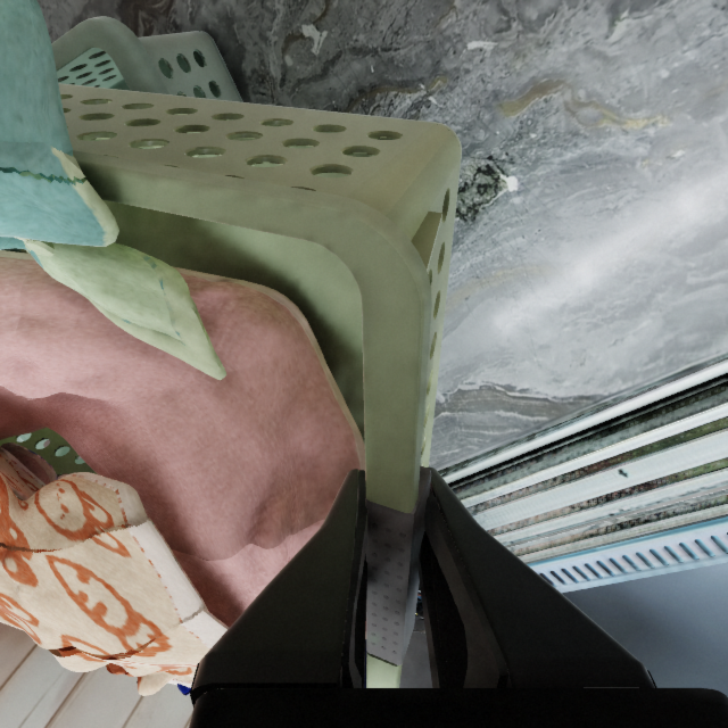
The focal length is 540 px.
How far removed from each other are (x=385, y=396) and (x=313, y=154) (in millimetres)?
56

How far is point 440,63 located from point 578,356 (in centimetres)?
18.1

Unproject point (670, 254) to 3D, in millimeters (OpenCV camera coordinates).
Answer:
(155, -56, 272)

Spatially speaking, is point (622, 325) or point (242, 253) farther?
point (622, 325)

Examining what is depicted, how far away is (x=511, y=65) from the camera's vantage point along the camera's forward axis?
24.6 centimetres

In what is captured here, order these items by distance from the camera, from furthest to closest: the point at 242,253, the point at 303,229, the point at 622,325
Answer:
the point at 622,325 → the point at 242,253 → the point at 303,229

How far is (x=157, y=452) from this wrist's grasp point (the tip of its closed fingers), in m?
0.081

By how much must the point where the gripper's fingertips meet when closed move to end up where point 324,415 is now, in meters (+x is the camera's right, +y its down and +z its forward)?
(-0.022, -0.016, 0.043)

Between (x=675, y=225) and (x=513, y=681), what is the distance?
0.258 metres

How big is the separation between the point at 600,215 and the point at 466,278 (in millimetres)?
79

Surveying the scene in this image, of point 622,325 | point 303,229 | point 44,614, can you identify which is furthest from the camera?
point 622,325

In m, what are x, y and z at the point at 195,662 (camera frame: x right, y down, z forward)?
(-0.058, 0.102, 0.185)

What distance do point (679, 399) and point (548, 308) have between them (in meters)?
0.113

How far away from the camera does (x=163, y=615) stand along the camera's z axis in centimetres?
17.0

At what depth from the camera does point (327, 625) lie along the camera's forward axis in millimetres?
80

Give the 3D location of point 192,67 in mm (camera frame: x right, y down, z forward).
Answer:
(-84, -145, 264)

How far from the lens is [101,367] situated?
17.0cm

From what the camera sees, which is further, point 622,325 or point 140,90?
point 622,325

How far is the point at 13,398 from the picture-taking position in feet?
0.629

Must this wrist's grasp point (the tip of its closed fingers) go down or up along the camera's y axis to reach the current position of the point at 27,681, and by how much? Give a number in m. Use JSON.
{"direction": "down", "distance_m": 0.322}

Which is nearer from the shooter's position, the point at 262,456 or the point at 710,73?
the point at 262,456

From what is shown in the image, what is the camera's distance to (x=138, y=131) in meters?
0.128

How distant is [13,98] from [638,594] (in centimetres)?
50.6

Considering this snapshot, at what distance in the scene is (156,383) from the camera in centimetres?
17.7

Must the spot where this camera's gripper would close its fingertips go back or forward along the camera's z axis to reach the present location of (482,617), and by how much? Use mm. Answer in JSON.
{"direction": "back", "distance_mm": 67}

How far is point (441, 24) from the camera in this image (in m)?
0.246

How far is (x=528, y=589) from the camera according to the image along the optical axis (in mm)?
90
